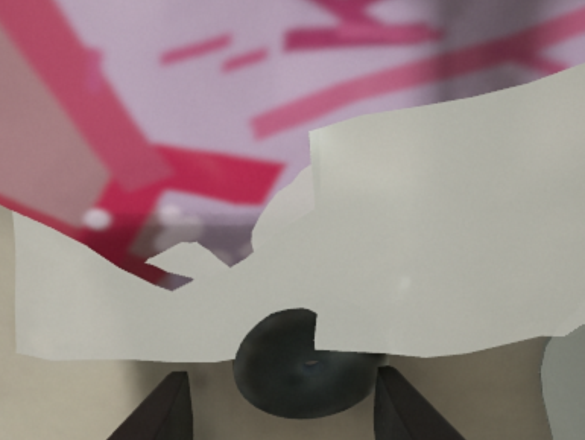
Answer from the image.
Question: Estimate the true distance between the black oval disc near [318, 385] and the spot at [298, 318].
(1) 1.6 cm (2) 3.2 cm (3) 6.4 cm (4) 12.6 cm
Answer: 1

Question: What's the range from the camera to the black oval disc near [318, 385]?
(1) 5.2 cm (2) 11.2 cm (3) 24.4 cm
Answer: 2

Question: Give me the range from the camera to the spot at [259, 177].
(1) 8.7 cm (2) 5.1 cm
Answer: 1

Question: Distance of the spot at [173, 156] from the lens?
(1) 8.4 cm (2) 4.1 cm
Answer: 1

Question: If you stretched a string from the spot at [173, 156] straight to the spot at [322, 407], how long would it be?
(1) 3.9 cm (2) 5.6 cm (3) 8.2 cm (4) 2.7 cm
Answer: 2

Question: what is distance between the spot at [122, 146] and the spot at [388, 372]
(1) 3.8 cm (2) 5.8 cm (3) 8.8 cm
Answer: 2

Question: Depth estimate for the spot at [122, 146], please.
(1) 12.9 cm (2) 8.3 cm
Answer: 2

